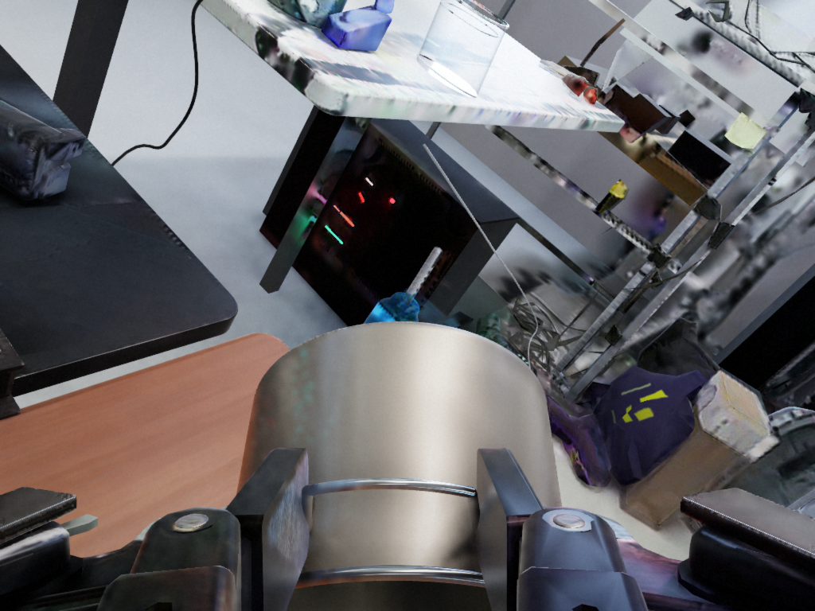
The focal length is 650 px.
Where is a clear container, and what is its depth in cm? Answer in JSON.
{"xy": [465, 50], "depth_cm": 88.3}
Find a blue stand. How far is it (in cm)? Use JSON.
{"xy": [365, 25], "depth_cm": 77.7}
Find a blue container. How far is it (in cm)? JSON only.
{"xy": [401, 301], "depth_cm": 161.3}
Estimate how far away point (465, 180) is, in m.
1.756
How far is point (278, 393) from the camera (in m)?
0.170
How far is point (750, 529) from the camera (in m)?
0.075
